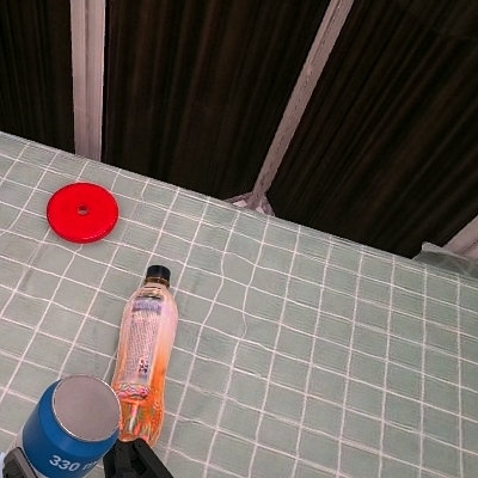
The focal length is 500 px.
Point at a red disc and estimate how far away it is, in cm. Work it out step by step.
Position in the image: (80, 192)
Endpoints: (46, 213), (118, 213)
Size in the image = 118 - 46 = 72 px
Real size ~ 9.6 cm
Distance from the camera = focal length * real size / size in the image = 500 * 9.6 / 72 = 66.7 cm
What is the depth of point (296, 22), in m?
0.949
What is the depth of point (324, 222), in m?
1.172
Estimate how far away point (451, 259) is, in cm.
75.8
